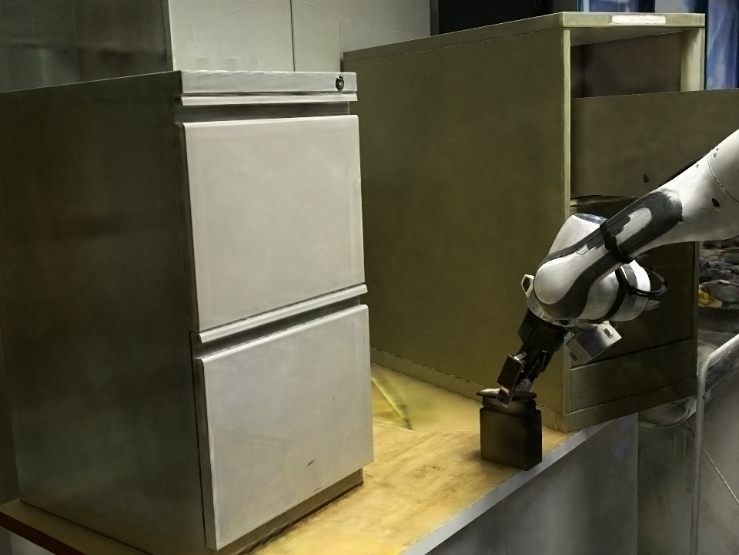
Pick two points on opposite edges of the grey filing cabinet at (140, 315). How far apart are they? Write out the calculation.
Real size ≈ 59.7 cm
Opposite edges: (0, 323), (365, 304)
Apparent size = sqrt((365 - 0)^2 + (323 - 304)^2) = 365 px
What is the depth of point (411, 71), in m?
1.908
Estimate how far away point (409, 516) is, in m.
1.354
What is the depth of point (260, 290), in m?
1.219
